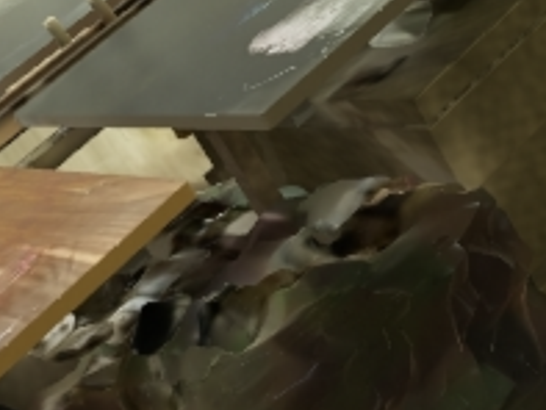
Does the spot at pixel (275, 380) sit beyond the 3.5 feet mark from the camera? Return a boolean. True
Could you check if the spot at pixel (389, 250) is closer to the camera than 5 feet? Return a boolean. False
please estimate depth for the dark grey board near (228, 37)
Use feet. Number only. 5.3
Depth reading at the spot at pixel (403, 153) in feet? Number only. 6.7
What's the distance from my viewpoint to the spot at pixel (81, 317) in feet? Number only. 7.4
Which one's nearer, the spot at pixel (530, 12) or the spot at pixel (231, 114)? spot at pixel (231, 114)
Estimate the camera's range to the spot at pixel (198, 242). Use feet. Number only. 7.4
